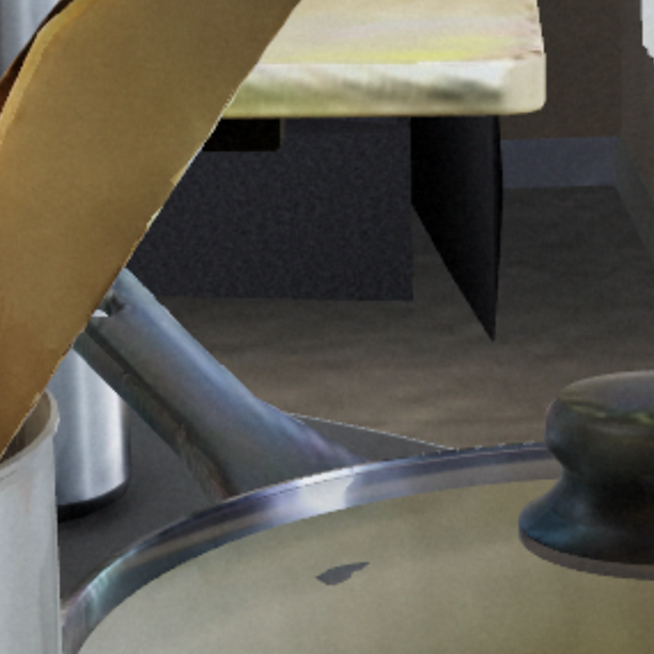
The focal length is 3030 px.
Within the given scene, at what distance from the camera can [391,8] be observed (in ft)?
4.677

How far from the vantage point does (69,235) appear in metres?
0.502

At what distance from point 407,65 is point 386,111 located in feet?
0.071

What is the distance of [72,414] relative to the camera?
967 millimetres

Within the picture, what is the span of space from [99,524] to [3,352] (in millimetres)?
471

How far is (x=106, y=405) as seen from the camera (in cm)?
97.8

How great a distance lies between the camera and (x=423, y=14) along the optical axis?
140.3 cm

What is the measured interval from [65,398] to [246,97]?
353 mm

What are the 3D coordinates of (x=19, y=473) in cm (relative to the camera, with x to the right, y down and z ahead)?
(-5.4, 2.6, 53.6)

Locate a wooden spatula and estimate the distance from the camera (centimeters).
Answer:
(8, 271), 50.4 centimeters

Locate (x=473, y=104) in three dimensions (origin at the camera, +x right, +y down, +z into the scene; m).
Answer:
(0.062, -0.094, 1.288)

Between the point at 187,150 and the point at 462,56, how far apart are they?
801 mm

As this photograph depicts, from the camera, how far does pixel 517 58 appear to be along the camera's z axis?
128.5 centimetres

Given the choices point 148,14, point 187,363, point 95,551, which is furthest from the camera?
point 95,551

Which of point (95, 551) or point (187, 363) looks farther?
point (95, 551)

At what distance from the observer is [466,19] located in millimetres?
1387

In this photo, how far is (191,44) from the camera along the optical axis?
487 mm

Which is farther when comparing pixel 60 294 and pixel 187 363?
pixel 187 363
